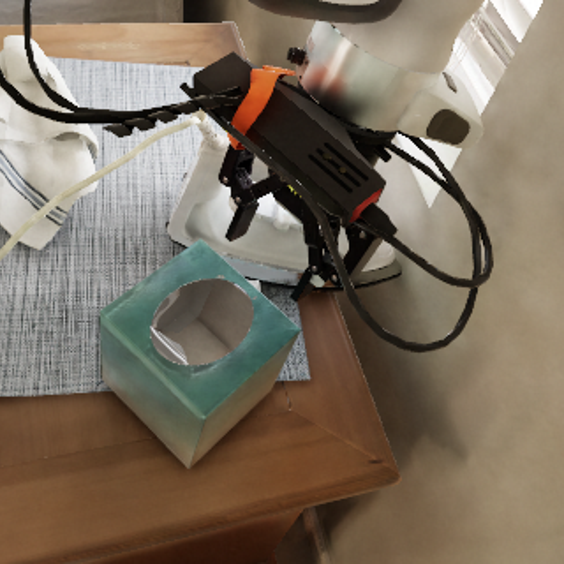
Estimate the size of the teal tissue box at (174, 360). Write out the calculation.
True span ≈ 15.8 cm
Edge pixels: (128, 405), (258, 281)
Span in the image = √((258 − 128)² + (405 − 281)²) = 180 px
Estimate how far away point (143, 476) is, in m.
0.584
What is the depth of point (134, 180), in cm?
75.7
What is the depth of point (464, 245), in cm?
62.0
